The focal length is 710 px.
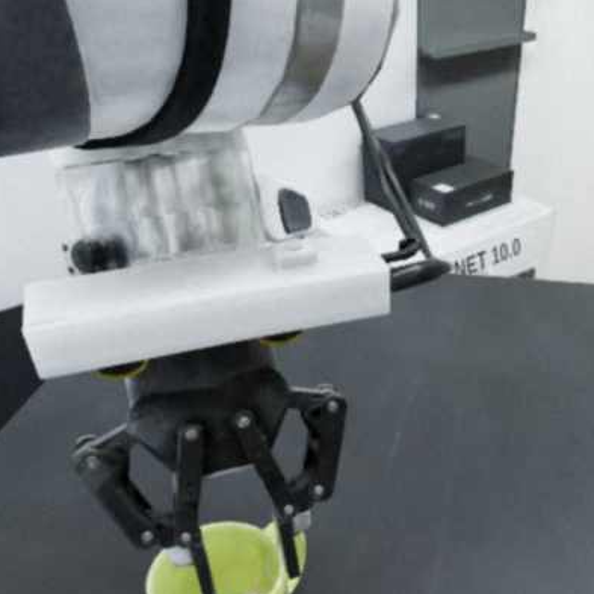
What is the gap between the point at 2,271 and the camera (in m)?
1.224

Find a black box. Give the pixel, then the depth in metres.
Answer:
(476, 180), 1.425 metres

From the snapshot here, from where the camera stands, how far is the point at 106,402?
77.2 cm

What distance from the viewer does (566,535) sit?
550 mm

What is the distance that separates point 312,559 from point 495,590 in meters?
0.150

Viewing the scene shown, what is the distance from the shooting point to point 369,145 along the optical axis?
1.273 ft

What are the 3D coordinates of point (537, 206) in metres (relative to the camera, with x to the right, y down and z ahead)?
(0.506, -0.192, 1.473)

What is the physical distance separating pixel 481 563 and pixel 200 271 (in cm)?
38.3

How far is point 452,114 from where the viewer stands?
5.314 ft

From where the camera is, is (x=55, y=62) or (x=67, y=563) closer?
(x=55, y=62)

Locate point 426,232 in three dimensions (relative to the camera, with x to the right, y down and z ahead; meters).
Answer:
(0.255, -0.126, 1.390)

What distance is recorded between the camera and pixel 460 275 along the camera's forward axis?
0.970 meters

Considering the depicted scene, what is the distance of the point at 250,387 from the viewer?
0.365 meters

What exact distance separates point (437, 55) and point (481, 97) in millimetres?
219

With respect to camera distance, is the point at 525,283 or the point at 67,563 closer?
the point at 67,563

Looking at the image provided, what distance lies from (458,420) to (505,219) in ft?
2.688

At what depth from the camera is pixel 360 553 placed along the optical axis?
0.557 metres

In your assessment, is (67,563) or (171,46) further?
(67,563)
